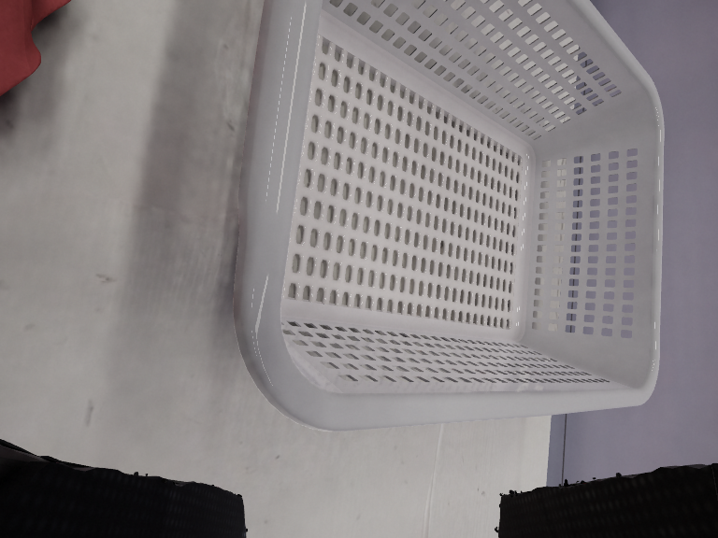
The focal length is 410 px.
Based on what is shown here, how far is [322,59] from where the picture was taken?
0.876ft

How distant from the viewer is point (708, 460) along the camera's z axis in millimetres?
363

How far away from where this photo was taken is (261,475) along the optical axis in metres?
0.238

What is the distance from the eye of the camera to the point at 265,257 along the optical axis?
0.126 metres

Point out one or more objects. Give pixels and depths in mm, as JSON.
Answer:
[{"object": "white plastic basket", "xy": [614, 124], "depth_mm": 368}]

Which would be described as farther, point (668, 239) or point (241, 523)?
point (668, 239)

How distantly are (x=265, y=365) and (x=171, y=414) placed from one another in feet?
0.385

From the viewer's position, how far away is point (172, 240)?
0.212m

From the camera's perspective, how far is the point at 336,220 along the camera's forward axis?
10.62 inches

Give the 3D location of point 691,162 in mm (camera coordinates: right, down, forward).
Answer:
(330, -105, 412)

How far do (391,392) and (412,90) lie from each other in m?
0.244

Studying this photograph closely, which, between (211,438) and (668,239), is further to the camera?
(668,239)

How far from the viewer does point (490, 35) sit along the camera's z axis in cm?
28.6

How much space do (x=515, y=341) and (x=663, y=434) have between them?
0.169 m

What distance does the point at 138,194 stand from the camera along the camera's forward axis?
20.4 cm

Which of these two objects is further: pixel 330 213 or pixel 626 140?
pixel 626 140

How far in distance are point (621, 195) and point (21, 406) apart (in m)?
0.434

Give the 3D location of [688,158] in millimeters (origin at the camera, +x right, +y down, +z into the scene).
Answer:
(330, -111, 414)
